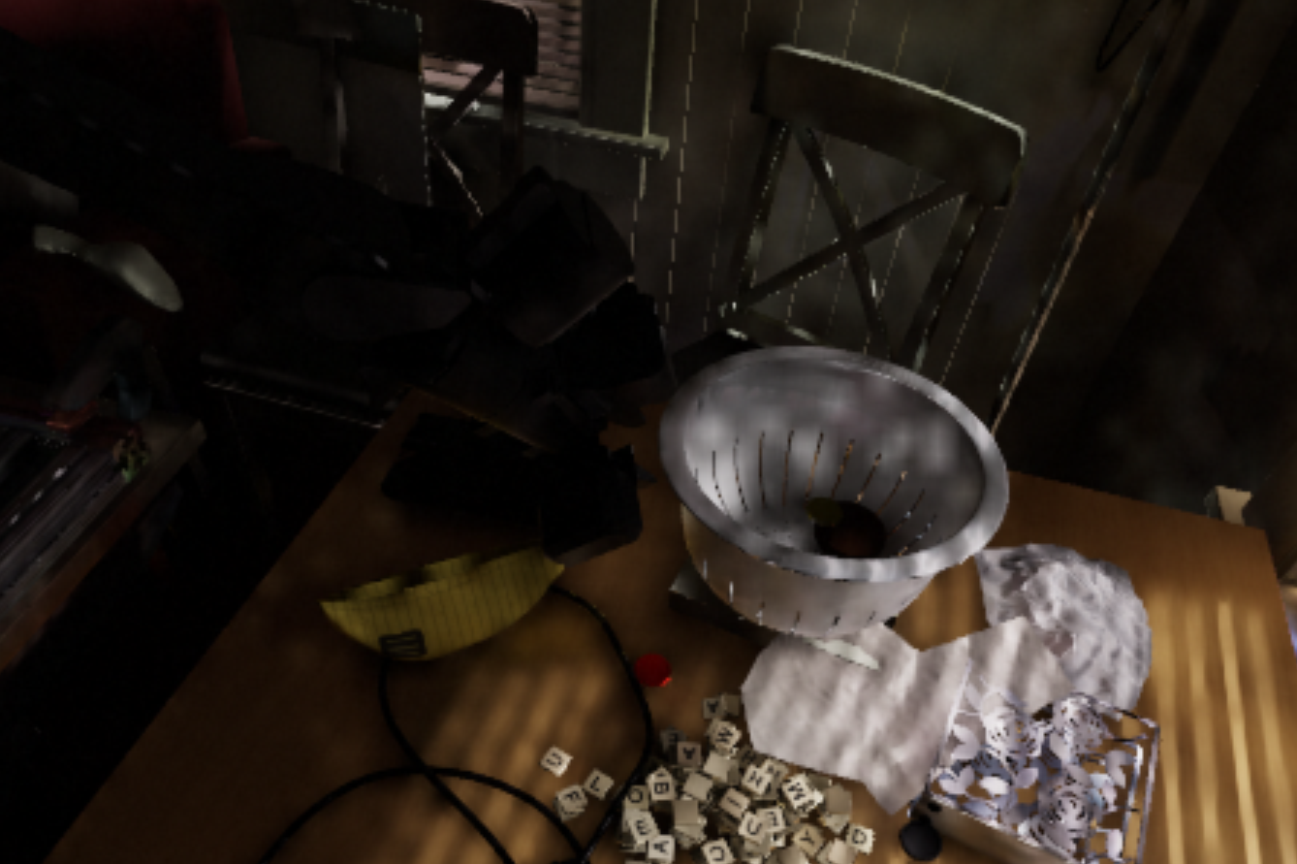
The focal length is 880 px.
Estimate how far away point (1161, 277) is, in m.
1.418
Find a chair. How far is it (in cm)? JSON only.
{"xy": [504, 27], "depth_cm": 133.4}
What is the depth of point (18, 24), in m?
1.495
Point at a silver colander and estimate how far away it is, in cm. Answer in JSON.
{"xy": [777, 580], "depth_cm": 63.8}
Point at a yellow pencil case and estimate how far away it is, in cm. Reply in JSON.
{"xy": [417, 626], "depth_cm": 71.0}
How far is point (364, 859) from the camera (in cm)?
62.5
